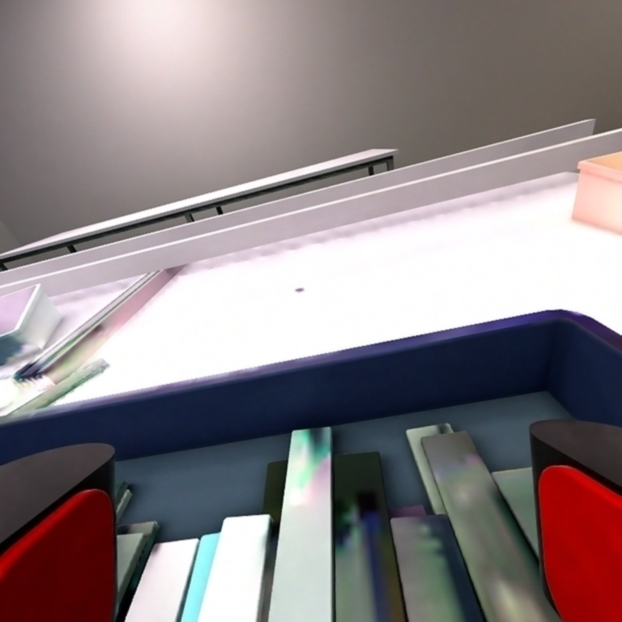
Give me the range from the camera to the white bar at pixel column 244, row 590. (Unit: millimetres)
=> 112 mm
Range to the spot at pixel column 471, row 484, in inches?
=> 4.9 in
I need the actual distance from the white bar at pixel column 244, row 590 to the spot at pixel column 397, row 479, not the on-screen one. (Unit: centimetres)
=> 8.2 cm
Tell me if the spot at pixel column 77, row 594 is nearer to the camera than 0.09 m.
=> Yes
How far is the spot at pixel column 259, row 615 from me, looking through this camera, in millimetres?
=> 107 mm
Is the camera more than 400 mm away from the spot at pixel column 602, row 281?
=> No
